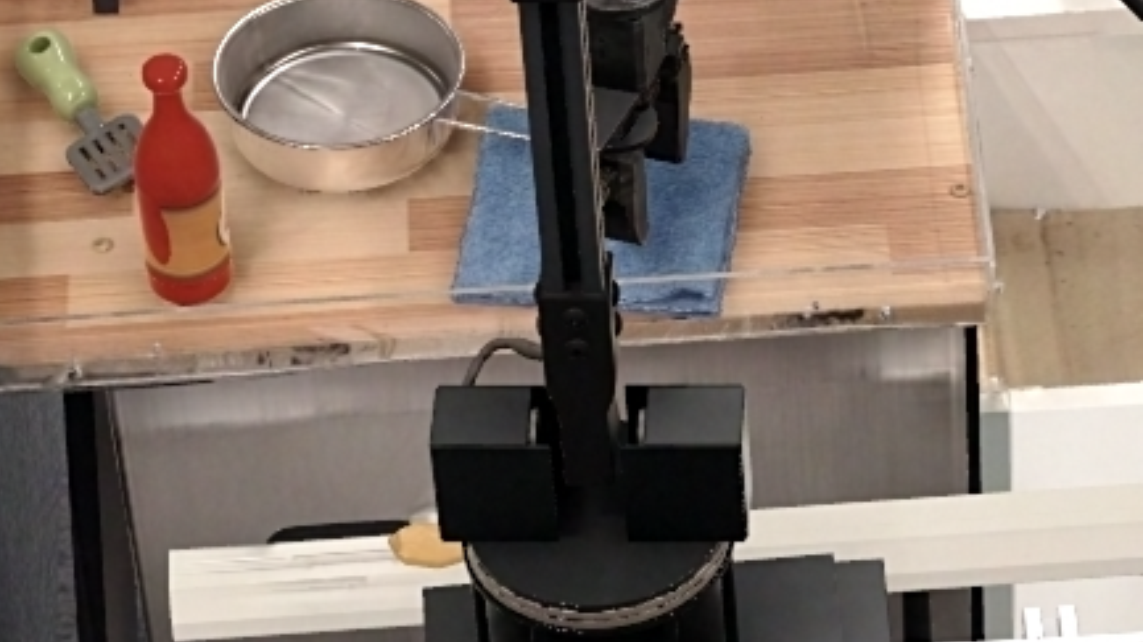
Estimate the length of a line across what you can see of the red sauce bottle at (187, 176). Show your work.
Real size ~ 3.3 cm
Edges: (134, 184), (221, 172)
Apparent size = sqrt((221 - 134)**2 + (184 - 172)**2) = 88 px
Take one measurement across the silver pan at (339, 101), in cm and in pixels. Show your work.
Real size ~ 9.9 cm
Edges: (229, 120), (464, 51)
Apparent size = sqrt((464 - 229)**2 + (120 - 51)**2) = 245 px
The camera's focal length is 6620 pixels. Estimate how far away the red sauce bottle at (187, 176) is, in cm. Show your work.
Depth = focal length * real size / apparent size = 6620 * 3.3 / 88 = 248.2 cm
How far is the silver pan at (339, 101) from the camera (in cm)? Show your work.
Depth = focal length * real size / apparent size = 6620 * 9.9 / 245 = 267.5 cm
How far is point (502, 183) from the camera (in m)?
2.60
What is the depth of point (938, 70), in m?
2.65
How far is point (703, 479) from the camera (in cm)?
231.2
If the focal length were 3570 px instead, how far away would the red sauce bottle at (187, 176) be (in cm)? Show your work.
Depth = focal length * real size / apparent size = 3570 * 3.3 / 88 = 133.9 cm
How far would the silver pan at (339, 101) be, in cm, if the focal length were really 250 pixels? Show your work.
Depth = focal length * real size / apparent size = 250 * 9.9 / 245 = 10.1 cm
